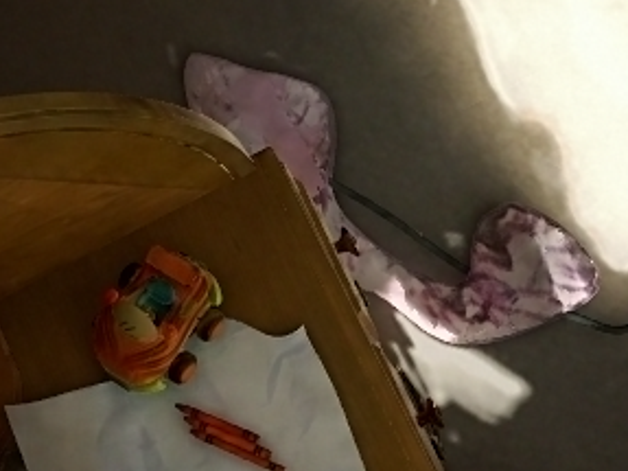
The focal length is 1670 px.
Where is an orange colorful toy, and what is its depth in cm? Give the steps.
Position in the image: (149, 338)
Edges: (118, 384), (194, 259)
Apparent size = sqrt((194 - 118)**2 + (384 - 259)**2) = 146 px
Actual size ~ 12.9 cm
Depth = focal length * actual size / apparent size = 1670 * 12.9 / 146 = 147.6 cm
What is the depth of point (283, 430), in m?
1.430
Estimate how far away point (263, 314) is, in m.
1.461
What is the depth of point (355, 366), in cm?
143.6
